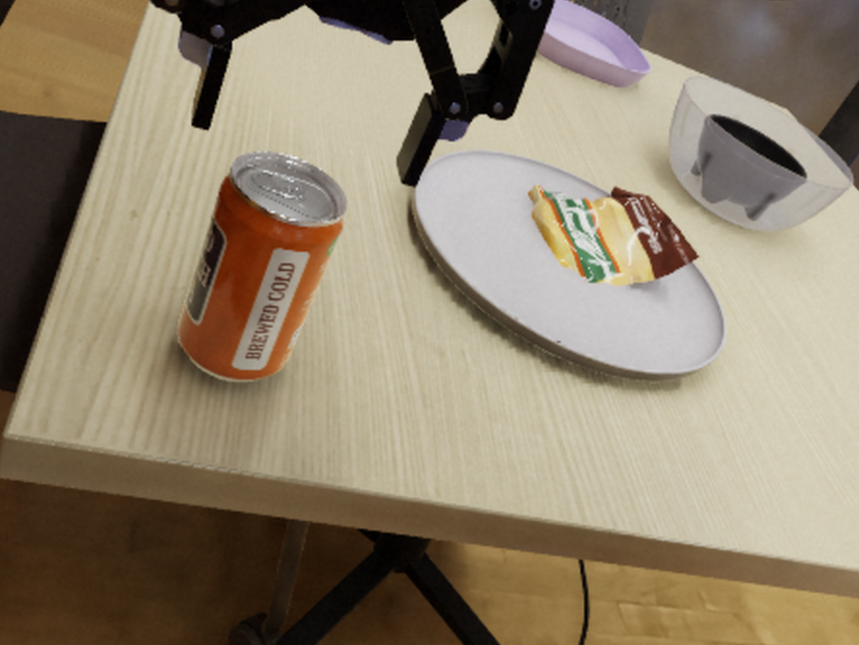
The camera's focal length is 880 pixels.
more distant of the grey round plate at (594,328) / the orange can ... grey round plate
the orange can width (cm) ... 5.6
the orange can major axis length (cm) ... 11.3
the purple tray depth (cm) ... 117.8
